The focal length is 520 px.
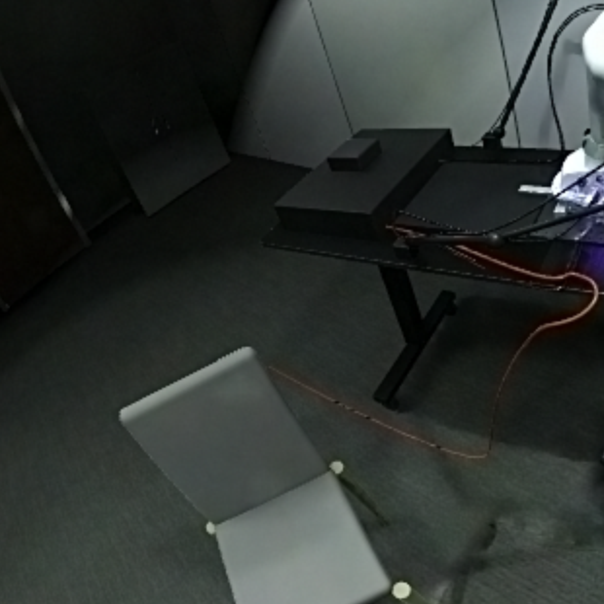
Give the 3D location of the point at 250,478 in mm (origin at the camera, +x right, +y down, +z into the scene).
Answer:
(-141, 432, 1233)

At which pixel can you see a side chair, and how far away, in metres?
[234,437], 1.177 metres

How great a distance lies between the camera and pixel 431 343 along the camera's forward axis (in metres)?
2.061

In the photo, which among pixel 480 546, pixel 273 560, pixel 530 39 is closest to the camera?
pixel 273 560

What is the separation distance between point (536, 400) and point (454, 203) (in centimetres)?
83.7

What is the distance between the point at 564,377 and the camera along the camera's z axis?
5.464 ft

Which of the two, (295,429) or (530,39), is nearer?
(295,429)

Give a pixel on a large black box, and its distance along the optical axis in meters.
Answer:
(417,149), 1.429 meters

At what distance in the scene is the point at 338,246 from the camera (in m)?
1.356

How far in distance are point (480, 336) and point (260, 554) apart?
1.259 m

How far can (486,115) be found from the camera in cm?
217.4

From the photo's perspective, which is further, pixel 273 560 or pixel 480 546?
pixel 480 546

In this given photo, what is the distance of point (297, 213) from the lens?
4.694 ft

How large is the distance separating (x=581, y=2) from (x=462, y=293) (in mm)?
1327

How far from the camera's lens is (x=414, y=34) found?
2.184 metres

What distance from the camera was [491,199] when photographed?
121.3cm

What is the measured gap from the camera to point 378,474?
1712mm

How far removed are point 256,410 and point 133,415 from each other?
0.919 ft

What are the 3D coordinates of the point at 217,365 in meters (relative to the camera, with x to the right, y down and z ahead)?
(-0.186, 0.137, 1.113)
